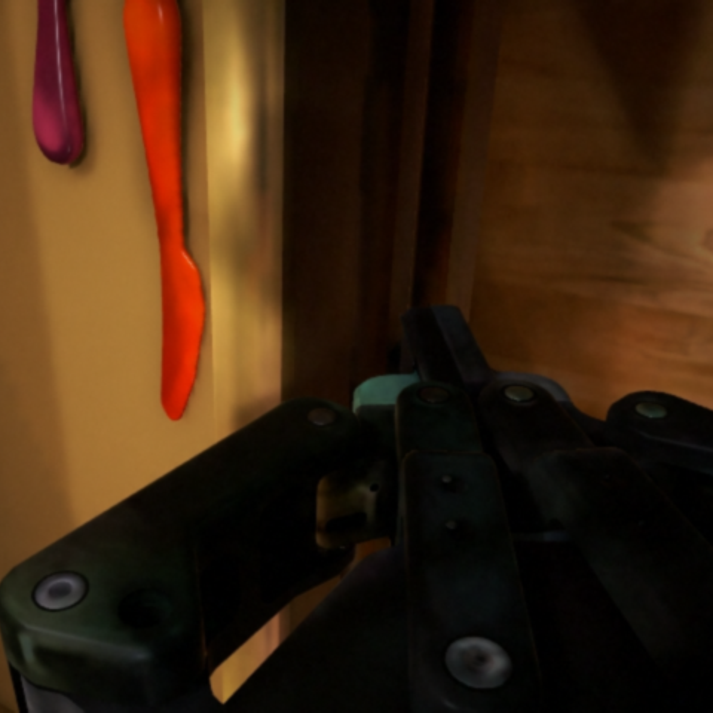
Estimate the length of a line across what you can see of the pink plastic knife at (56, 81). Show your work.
Physical size ≈ 1.7 cm
Endpoints: (34, 84), (75, 79)
Size in the image = √((75 - 34)² + (84 - 79)²) = 41 px
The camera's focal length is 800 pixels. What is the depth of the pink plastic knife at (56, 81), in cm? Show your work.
Distance = focal length × physical size / size in the image = 800 × 1.7 / 41 = 33.2 cm
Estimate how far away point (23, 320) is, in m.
0.377
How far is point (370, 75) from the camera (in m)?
0.192
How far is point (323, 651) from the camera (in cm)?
8.3
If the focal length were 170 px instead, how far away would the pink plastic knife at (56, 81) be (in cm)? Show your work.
Distance = focal length × physical size / size in the image = 170 × 1.7 / 41 = 7.0 cm
